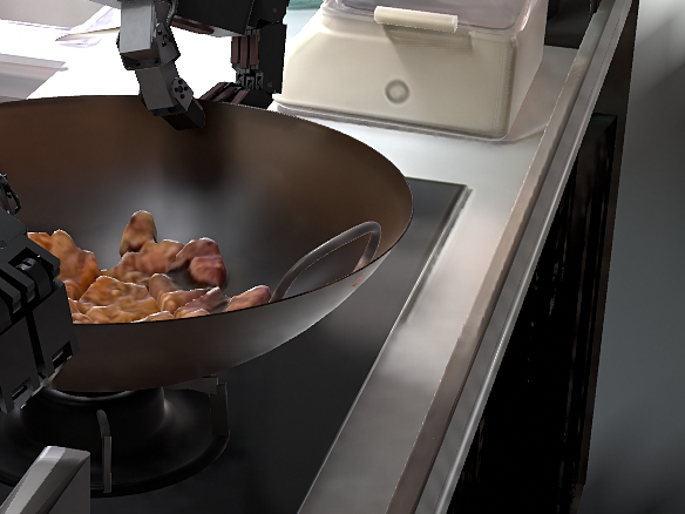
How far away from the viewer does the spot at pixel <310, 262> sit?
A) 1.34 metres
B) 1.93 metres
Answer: A
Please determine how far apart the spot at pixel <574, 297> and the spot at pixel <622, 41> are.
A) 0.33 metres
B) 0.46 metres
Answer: B
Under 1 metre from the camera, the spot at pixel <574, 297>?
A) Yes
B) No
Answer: B
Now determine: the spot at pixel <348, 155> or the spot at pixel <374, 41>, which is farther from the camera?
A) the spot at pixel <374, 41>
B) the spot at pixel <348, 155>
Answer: A
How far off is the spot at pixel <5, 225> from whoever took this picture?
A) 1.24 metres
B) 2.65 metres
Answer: A
